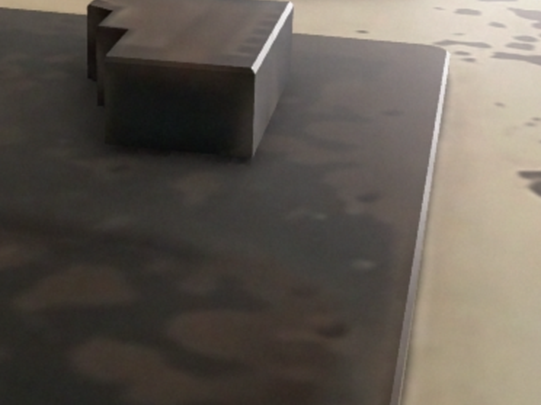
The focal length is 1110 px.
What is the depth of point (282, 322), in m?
0.140
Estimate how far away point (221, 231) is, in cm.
16.5
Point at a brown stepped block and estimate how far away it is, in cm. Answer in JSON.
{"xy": [204, 66], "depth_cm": 18.7}
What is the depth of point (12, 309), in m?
0.141
